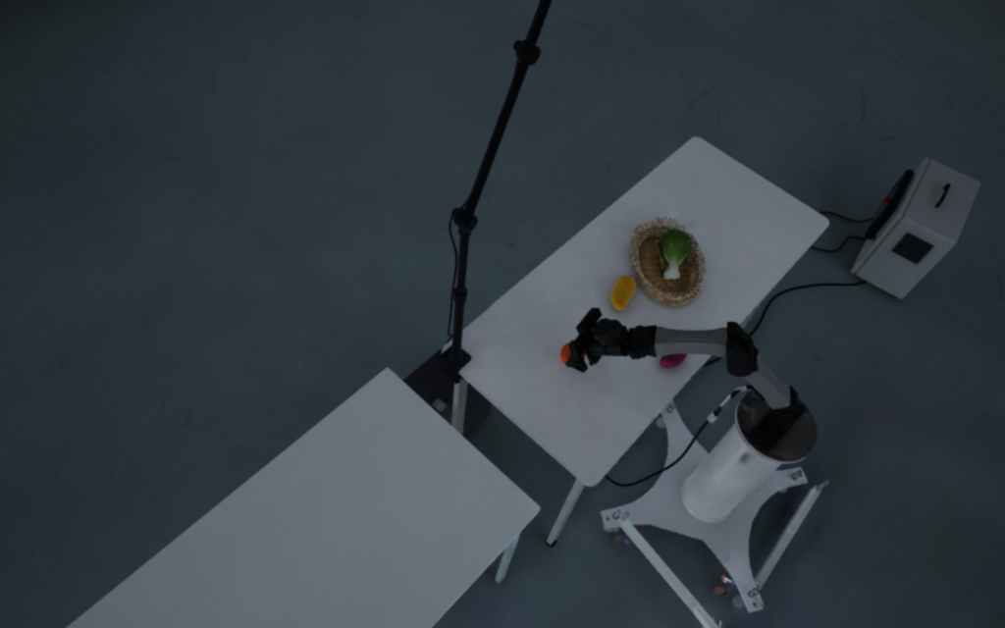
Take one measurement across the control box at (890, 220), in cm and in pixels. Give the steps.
Real size ~ 60.9 cm
Opposite edges: (860, 278), (923, 159)
Apparent size = sqrt((923 - 860)**2 + (278 - 159)**2) = 135 px
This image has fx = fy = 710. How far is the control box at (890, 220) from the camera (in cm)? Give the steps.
Depth = focal length * real size / apparent size = 710 * 60.9 / 135 = 320.3 cm
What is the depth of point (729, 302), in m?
2.327
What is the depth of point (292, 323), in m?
3.005
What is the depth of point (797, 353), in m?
3.152
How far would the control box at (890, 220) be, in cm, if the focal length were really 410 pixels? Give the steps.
Depth = focal length * real size / apparent size = 410 * 60.9 / 135 = 185.0 cm
